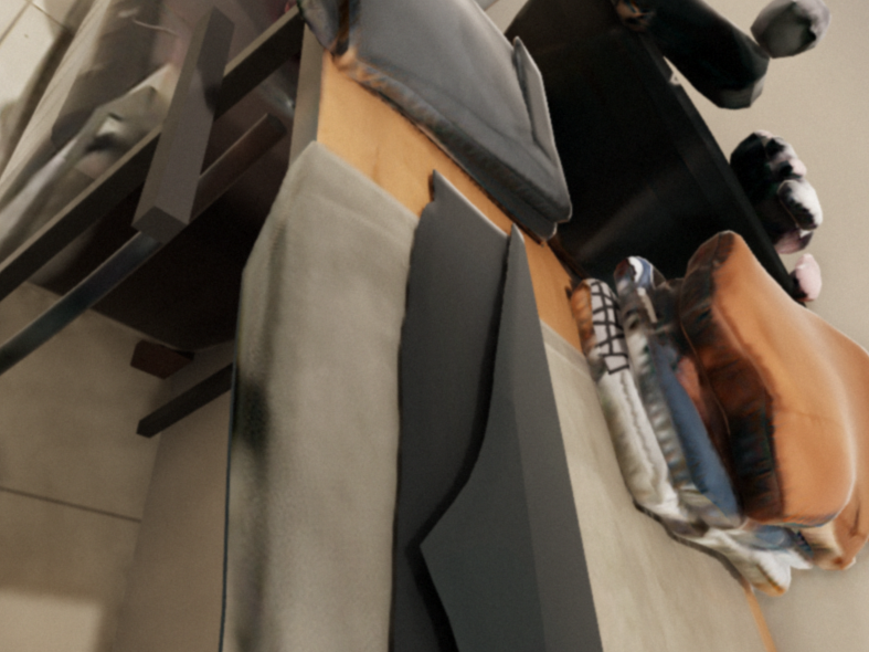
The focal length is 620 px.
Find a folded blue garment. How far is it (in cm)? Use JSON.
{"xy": [695, 471], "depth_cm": 35.2}
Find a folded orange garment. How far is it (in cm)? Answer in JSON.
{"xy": [803, 411], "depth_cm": 35.7}
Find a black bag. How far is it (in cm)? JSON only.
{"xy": [739, 76], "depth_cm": 47.0}
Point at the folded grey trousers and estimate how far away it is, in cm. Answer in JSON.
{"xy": [398, 44], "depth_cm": 33.2}
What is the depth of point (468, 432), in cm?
24.6
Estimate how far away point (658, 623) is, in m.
0.32
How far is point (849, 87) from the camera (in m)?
0.68
